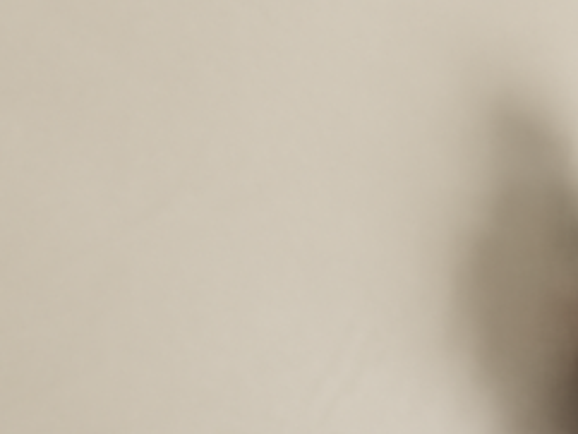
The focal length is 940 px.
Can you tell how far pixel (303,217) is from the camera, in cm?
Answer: 23.6 centimeters.
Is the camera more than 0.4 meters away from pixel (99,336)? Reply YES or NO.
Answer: NO.
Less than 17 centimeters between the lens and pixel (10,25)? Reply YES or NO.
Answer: NO.
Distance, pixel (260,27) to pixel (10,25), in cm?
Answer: 5.5 centimeters.
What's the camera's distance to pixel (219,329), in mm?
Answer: 229 millimeters.
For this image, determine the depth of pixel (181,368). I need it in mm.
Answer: 226 millimeters.
